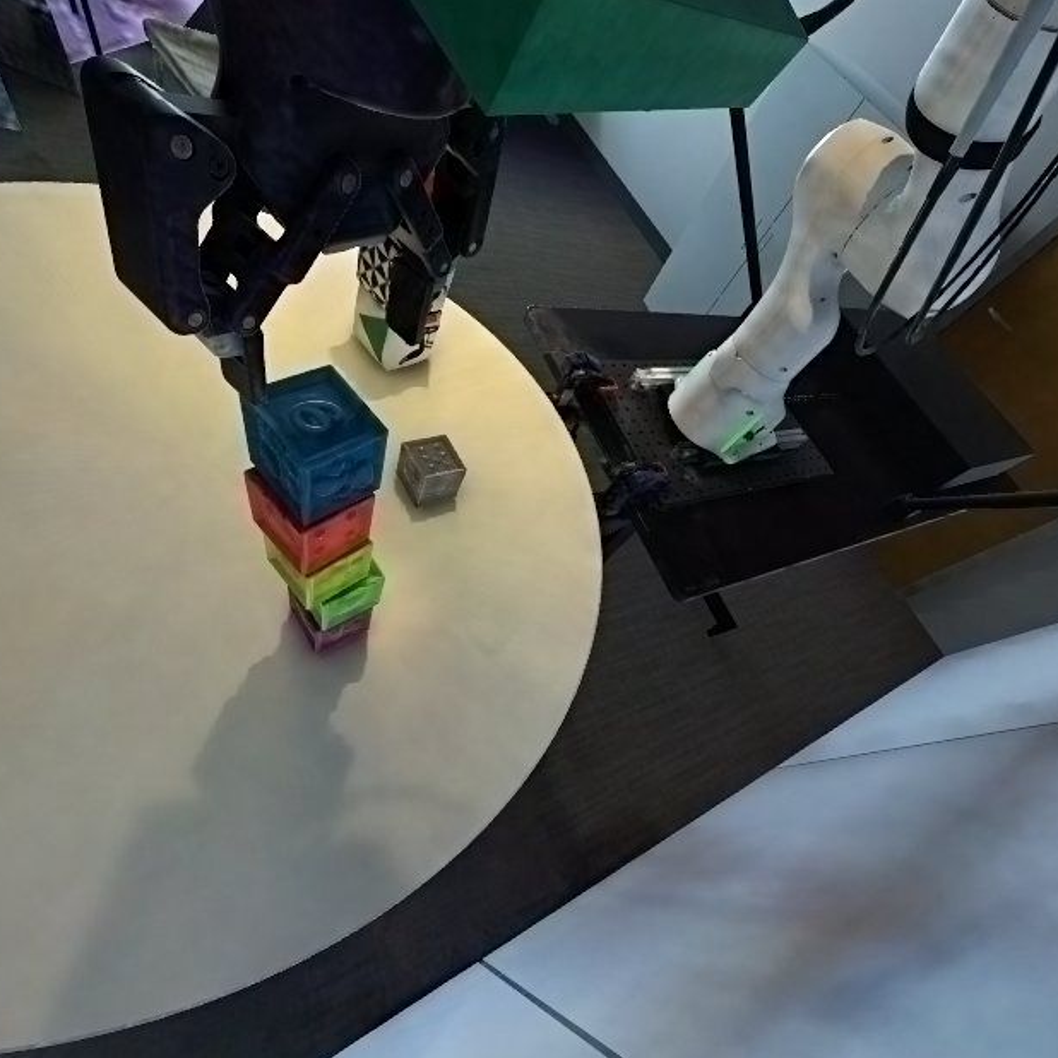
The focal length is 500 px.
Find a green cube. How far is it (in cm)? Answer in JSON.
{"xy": [370, 589], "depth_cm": 42.0}
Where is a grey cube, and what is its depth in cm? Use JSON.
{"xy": [428, 480], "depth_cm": 54.4}
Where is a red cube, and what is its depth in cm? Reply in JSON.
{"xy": [356, 517], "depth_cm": 32.6}
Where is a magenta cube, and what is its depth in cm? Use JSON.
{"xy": [312, 634], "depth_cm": 45.7}
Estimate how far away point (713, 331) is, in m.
1.100
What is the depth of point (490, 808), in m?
0.454
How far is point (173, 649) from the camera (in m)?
0.426
